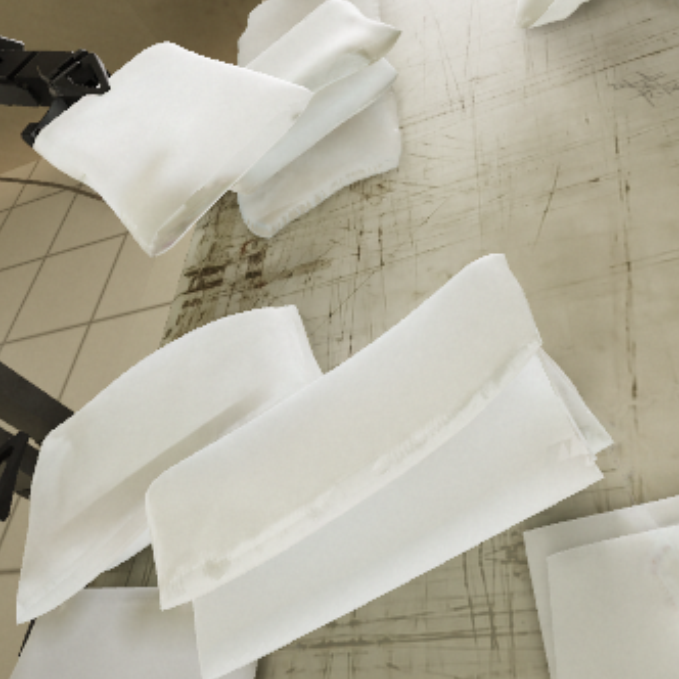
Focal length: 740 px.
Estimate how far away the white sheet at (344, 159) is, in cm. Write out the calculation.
Real size ≈ 29.3 cm
Opposite edges: (249, 226), (398, 123)
Size in pixels = sqrt((398 - 249)^2 + (226 - 123)^2) = 181 px
Distance = focal length * real size / size in pixels = 740 * 29.3 / 181 = 119.8 cm
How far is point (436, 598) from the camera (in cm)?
69.5
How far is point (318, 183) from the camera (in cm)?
117.5
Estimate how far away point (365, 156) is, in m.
1.16
